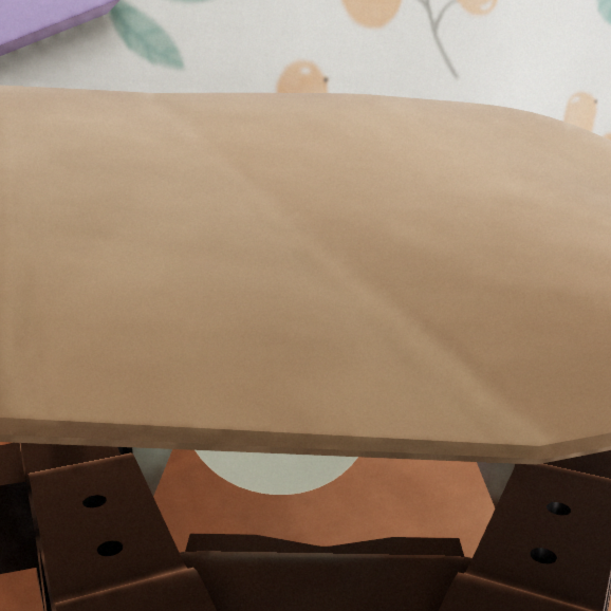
Measured from the camera, is point (x=307, y=530) farther than point (x=523, y=132)?
A. No
B. Yes
B. Yes
Tell me how far into the scene point (x=516, y=142) sits, measured from the camera.
A. 0.080 metres
B. 0.138 metres
B. 0.138 metres
If I'm looking through this camera, how far away is point (x=514, y=132)?
A. 0.146 metres
B. 0.098 metres
C. 0.217 metres
A. 0.146 metres
How far away does point (x=8, y=124) sit from the point where this was shot?
A. 0.064 metres
B. 0.099 metres
C. 0.041 metres
B. 0.099 metres
What's the z-distance of point (x=303, y=478) from the camera?
A. 0.156 metres
B. 0.342 metres
C. 0.750 metres
D. 0.071 metres
A. 0.156 metres
